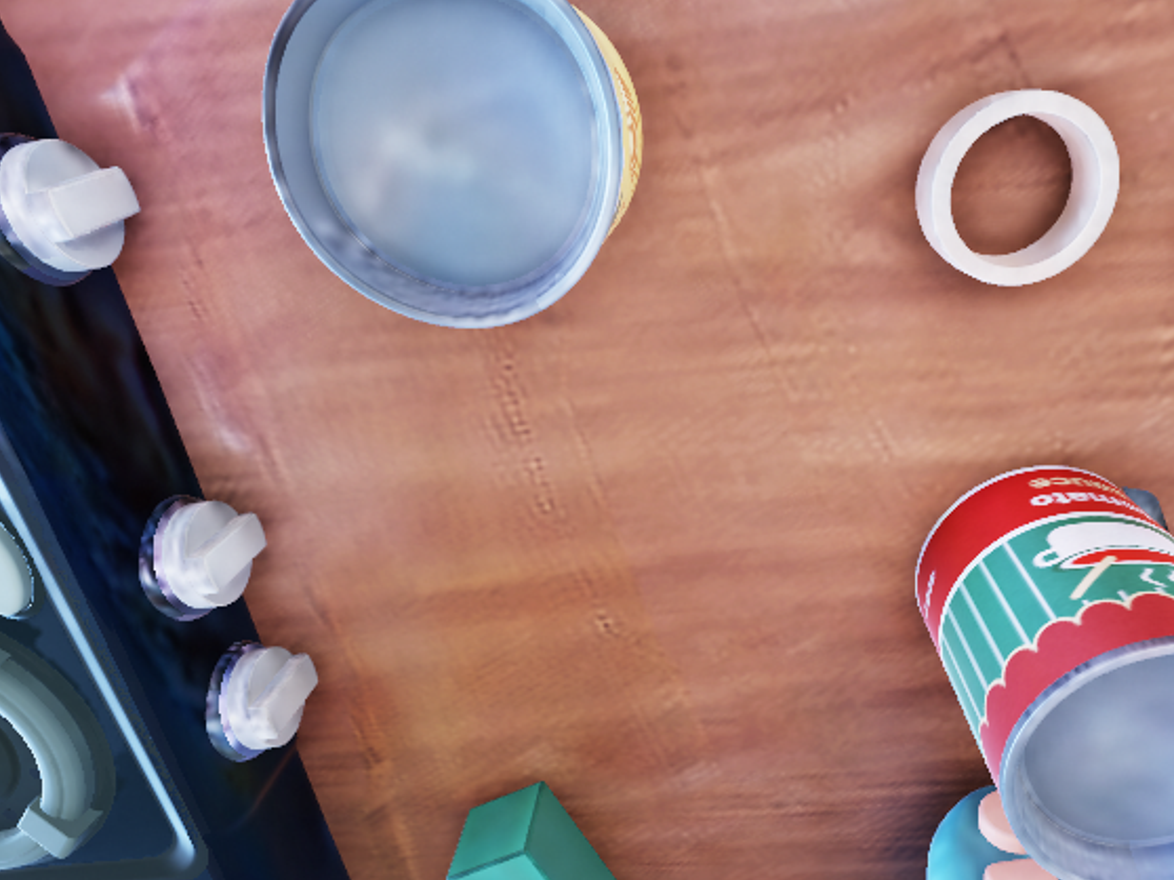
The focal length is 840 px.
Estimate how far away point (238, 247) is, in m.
0.214
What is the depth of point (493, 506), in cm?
24.0
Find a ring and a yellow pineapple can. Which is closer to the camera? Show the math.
Ring: pixel (1095, 209), depth ≈ 18.7 cm
Yellow pineapple can: pixel (442, 146), depth ≈ 15.8 cm
Depths: 15.8 < 18.7
Answer: yellow pineapple can
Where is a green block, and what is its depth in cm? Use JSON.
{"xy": [520, 834], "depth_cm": 25.9}
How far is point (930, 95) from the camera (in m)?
0.194
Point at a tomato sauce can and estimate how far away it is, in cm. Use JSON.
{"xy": [1031, 634], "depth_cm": 17.6}
